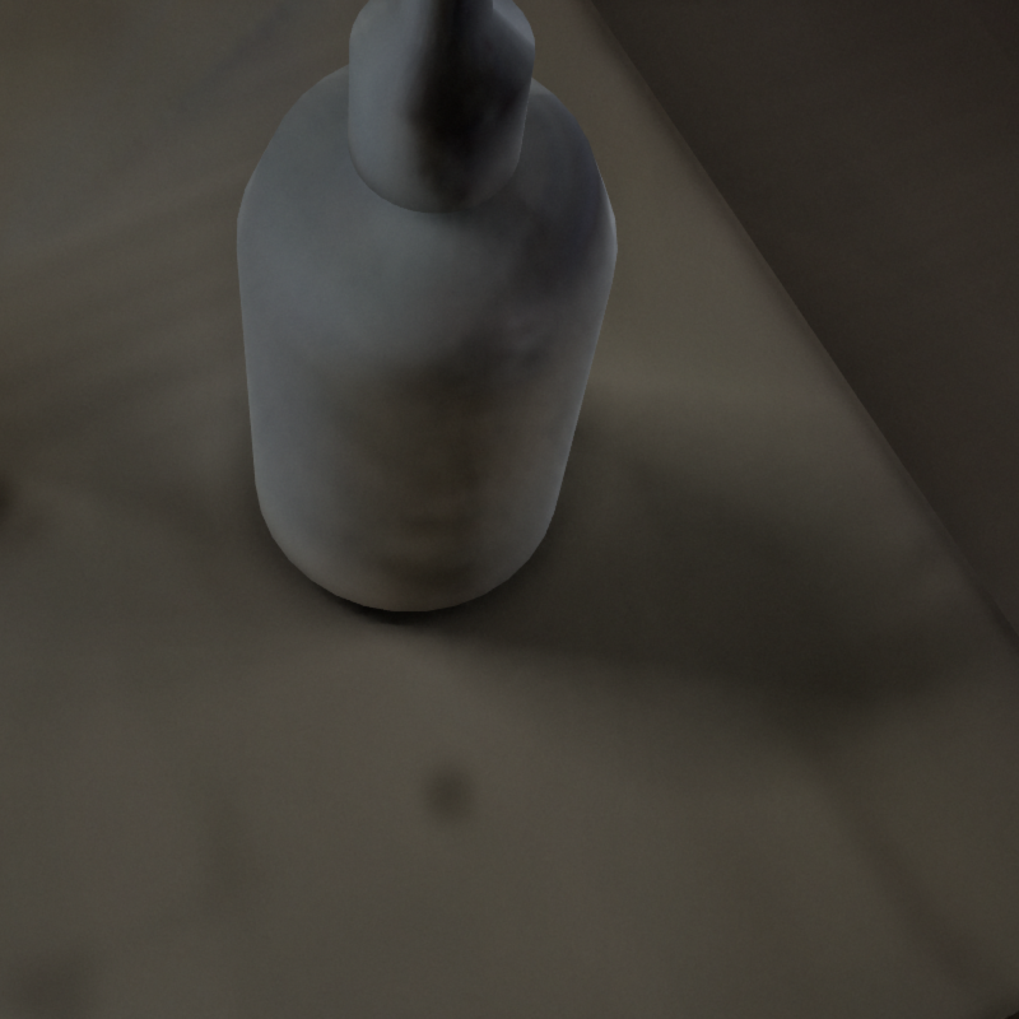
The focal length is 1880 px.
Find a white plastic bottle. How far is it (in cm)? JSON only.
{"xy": [413, 218], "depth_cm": 17.9}
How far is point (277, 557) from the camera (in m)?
0.246
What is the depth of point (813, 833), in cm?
23.0
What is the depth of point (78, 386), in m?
0.257
